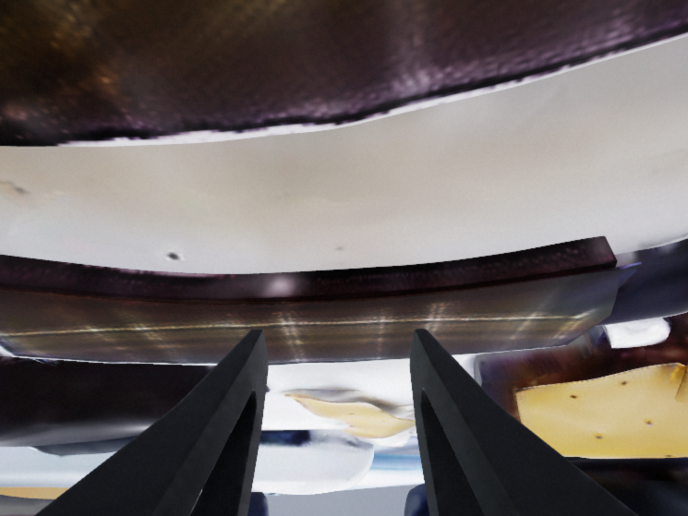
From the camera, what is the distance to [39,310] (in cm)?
23.2

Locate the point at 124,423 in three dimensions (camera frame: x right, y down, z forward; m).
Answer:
(-0.242, 0.182, 0.404)

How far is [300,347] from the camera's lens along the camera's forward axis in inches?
11.47

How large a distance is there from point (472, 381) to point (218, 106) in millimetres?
129

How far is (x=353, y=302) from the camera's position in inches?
9.18

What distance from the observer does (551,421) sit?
343 mm

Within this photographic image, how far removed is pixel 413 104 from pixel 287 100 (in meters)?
0.048

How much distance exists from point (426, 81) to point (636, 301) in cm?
22.6

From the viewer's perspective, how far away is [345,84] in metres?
0.134

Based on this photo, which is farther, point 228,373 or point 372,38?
point 372,38

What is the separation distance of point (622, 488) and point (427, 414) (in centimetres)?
45.5

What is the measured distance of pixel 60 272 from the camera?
226 millimetres

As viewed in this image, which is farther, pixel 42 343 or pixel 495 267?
pixel 42 343

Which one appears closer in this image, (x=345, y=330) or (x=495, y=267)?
(x=495, y=267)

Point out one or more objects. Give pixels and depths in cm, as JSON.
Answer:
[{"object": "tan scrap", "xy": [368, 424], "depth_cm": 54.9}]

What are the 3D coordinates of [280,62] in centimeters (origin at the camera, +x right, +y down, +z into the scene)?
(-2.2, -6.7, 12.7)

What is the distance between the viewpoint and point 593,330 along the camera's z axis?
0.325 m

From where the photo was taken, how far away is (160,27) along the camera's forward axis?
0.384ft
